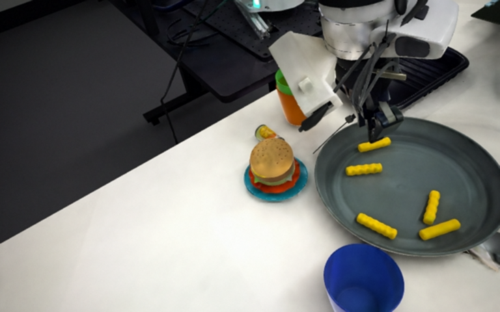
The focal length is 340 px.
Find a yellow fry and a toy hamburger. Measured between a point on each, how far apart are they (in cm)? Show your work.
Yellow fry: at (362, 149), depth: about 55.3 cm
Toy hamburger: at (267, 164), depth: about 49.7 cm
Gap across the image: about 15.8 cm
Depth gap = 55.3 - 49.7 = 5.6 cm
Total distance = sqrt(gap across the image^2 + depth gap^2) = sqrt(15.8^2 + 5.6^2) = 16.8 cm
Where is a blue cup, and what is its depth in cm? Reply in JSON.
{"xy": [358, 286], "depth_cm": 41.8}
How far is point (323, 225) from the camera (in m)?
0.486
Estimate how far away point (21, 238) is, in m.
0.545
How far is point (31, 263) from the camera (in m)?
0.510
